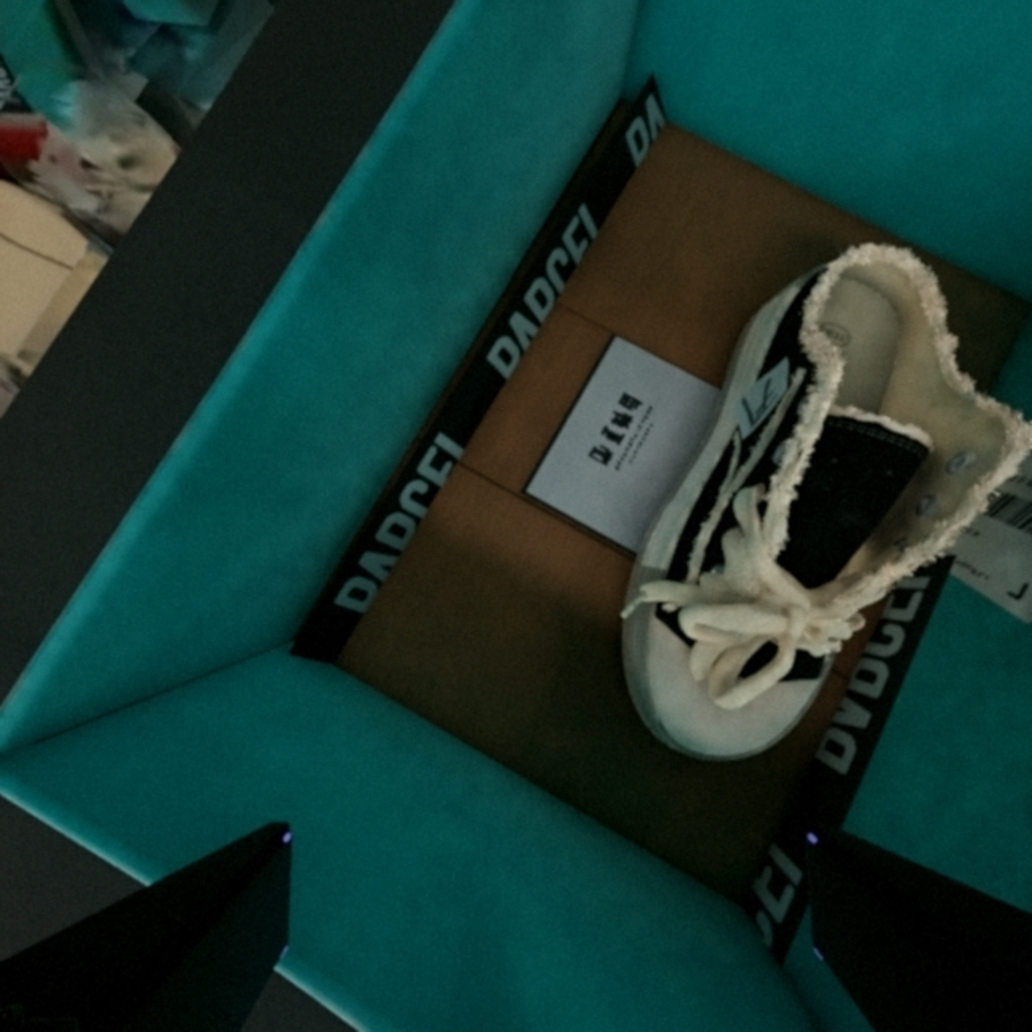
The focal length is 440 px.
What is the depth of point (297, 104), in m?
0.28
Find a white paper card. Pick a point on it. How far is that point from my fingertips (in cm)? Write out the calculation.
Where the fingertips would meet: at (549, 883), depth ≈ 7.5 cm
White paper card: at (618, 463), depth ≈ 25.5 cm
Ahead = object depth − fingertip depth = 25.5 − 7.5 = 18.0 cm
Right of the fingertips ≈ 5.4 cm
Down from the fingertips ≈ -9.4 cm
Straight-line distance = √(ahead² + right² + down²) = √(18.0² + 5.4² + (-9.4)²) = 21.0 cm
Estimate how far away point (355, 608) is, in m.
0.24
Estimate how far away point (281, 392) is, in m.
0.13
